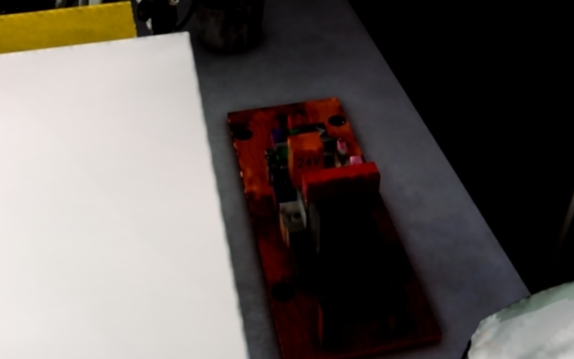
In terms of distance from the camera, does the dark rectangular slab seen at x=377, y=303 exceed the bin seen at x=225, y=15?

no

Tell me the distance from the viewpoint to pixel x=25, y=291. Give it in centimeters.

approximately 24.7 cm

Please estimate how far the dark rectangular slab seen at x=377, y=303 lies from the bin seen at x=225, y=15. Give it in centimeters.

approximately 42.9 cm

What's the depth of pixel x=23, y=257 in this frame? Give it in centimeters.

approximately 25.9 cm

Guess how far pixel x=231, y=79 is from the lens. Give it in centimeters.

approximately 76.9 cm

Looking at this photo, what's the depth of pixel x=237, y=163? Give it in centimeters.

approximately 66.5 cm

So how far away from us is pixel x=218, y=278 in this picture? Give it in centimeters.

approximately 25.0 cm

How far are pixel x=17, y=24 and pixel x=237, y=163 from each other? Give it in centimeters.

approximately 26.0 cm

